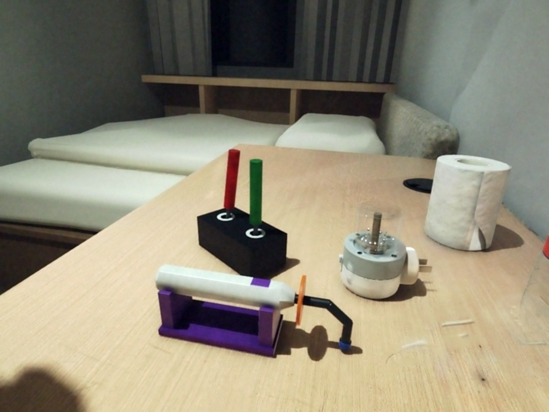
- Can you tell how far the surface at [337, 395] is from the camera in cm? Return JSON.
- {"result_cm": 21.1}
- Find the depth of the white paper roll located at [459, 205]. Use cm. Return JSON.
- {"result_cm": 37.4}
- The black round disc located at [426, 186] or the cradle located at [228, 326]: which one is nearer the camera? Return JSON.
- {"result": "cradle"}
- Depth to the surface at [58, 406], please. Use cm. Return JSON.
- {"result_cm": 19.9}
